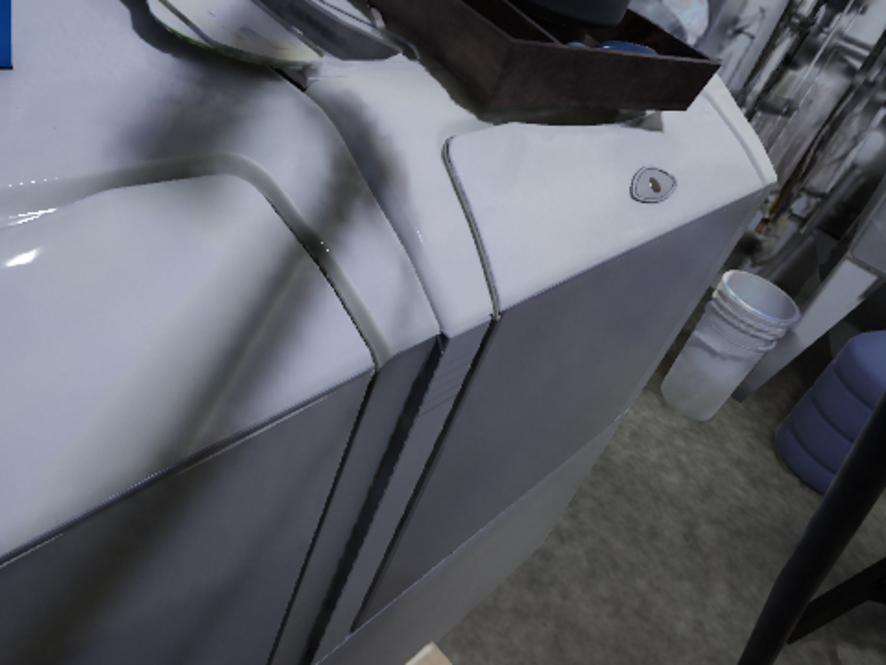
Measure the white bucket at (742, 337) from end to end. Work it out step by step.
Actual span ≈ 40.7 cm
Opposite edges: (668, 404), (771, 284)
Span in the image = √((771 - 668)² + (404 - 284)²) = 158 px
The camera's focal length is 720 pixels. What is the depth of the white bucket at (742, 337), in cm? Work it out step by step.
Depth = focal length × actual span / span in the image = 720 × 40.7 / 158 = 185.5 cm
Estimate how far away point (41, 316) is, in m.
0.31
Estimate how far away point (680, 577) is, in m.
1.47
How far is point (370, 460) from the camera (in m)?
0.52
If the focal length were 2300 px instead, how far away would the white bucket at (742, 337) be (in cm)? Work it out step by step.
Depth = focal length × actual span / span in the image = 2300 × 40.7 / 158 = 592.5 cm
